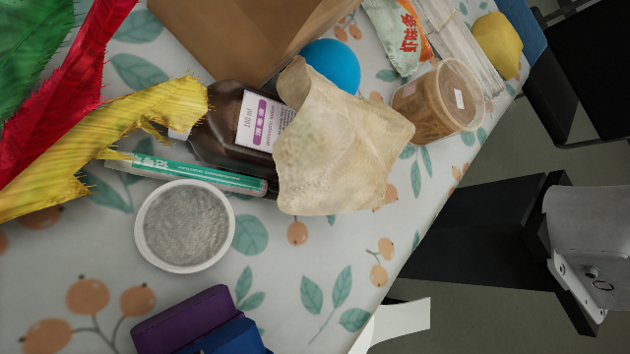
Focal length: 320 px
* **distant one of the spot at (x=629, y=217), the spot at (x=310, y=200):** spot at (x=629, y=217)
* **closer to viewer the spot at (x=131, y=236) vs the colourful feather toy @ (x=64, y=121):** colourful feather toy @ (x=64, y=121)
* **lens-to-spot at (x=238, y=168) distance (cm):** 24.2
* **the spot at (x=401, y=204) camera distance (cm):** 34.9
